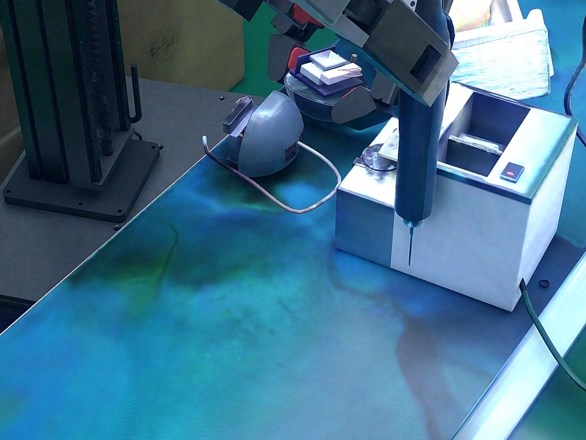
Of pixel (194, 30) and the grey cover at (264, 143), the camera is closer to the grey cover at (264, 143).
The distance between the camera and the thin dark cable at (538, 322) comes out to 3.7ft.
Measured point to point, the grey cover at (264, 143) and the thin dark cable at (538, 322) are 1.1ft apart.
For pixel (530, 260) versus pixel (115, 20), the deeper object is pixel (115, 20).
